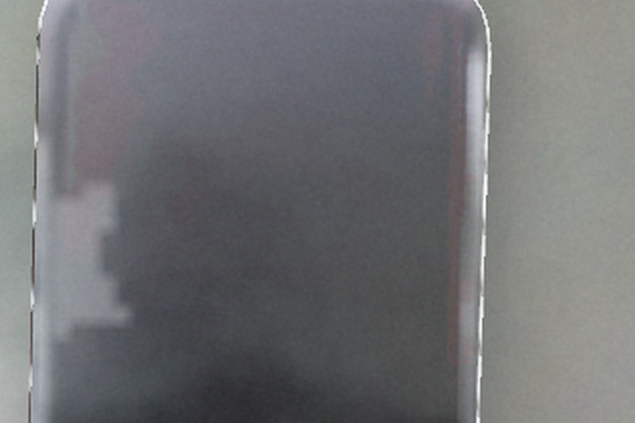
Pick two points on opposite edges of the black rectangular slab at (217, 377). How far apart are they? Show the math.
Physical span ≈ 7.7 cm
Edges: (29, 373), (479, 384)
Span in the image = √((479 - 29)² + (384 - 373)²) = 450 px
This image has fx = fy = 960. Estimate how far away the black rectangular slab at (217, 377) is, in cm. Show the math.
Distance = focal length × physical span / span in the image = 960 × 7.7 / 450 = 16.4 cm
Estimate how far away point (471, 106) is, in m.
0.164
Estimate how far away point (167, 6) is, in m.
0.164
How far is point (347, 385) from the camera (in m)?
0.164
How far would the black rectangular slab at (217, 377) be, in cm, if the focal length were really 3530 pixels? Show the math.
Distance = focal length × physical span / span in the image = 3530 × 7.7 / 450 = 60.4 cm
